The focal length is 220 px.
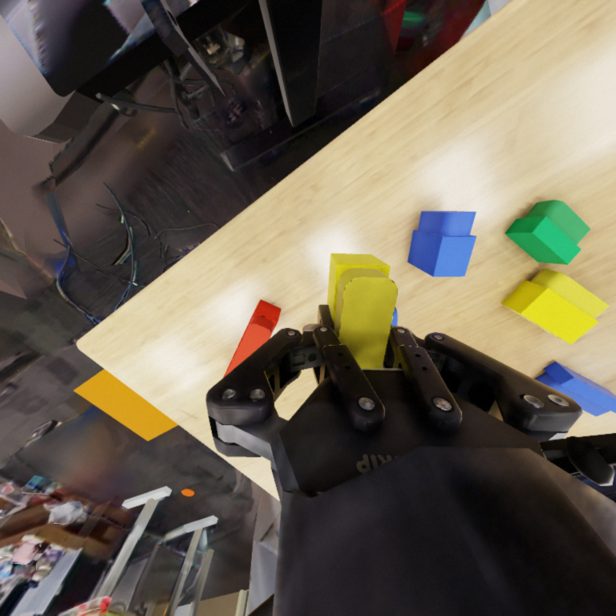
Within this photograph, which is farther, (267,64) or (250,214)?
(267,64)

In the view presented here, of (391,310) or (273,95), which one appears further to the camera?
(273,95)

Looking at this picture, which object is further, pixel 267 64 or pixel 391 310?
pixel 267 64

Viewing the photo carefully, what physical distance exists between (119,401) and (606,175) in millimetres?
2141

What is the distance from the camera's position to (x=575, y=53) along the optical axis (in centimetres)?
19.3

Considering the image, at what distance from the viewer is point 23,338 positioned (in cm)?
125.4

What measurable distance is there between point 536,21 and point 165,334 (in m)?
0.509

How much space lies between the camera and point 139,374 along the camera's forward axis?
0.352 m

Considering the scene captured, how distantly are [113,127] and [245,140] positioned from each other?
1.700 feet

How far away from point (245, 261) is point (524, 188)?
324 mm

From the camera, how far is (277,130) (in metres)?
0.813

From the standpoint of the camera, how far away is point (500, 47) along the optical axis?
0.192 metres

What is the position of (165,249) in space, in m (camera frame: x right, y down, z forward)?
(-0.675, -0.280, 1.034)

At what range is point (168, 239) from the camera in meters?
1.016

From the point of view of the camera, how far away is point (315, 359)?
12.3 centimetres

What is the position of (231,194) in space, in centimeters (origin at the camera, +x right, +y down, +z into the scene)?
(-32.9, -48.7, 93.5)

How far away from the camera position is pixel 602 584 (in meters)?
0.024
